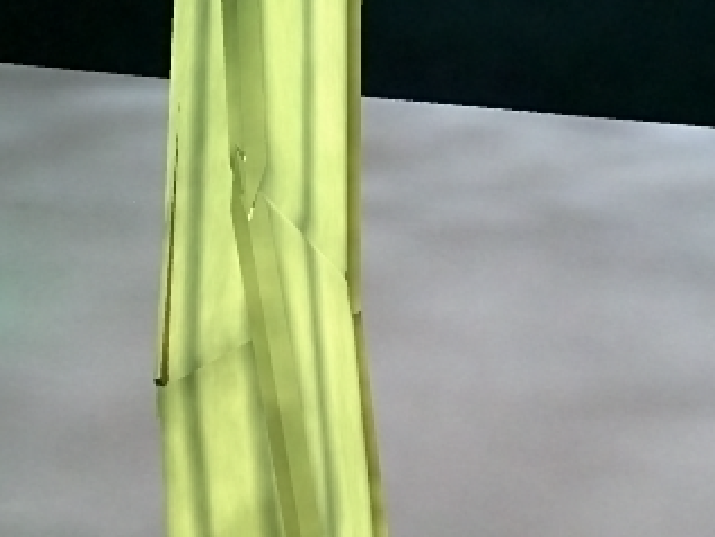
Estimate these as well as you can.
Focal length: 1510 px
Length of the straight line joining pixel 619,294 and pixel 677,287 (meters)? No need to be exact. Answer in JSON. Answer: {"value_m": 0.05}
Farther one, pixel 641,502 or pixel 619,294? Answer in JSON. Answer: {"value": "pixel 619,294"}
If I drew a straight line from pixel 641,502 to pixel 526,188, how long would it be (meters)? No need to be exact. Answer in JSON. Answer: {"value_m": 0.47}
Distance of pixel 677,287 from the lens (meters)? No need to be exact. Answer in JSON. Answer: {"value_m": 1.05}
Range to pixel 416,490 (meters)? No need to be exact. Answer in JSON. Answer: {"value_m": 0.79}
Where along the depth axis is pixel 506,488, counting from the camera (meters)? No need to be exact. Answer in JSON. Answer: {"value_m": 0.80}
